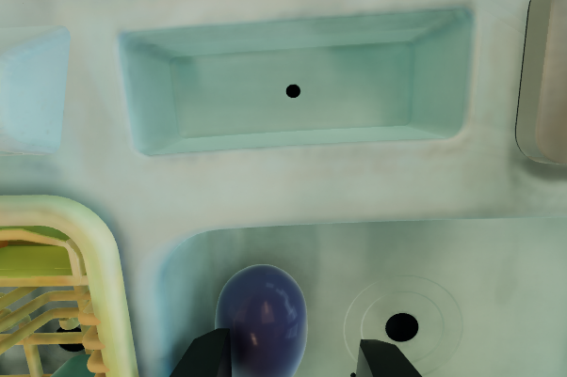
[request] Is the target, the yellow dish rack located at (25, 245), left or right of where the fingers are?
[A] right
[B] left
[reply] B
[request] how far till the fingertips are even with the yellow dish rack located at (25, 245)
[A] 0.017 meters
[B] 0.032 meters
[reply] A
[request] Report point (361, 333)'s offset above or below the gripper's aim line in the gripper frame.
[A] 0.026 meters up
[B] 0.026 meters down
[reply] B
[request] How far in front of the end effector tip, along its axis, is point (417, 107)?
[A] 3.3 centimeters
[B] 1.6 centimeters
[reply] B
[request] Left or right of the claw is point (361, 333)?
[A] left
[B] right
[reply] B
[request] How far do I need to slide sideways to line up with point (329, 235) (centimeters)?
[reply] 1.9 centimeters right
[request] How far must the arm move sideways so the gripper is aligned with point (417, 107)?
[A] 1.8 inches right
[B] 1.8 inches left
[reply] A
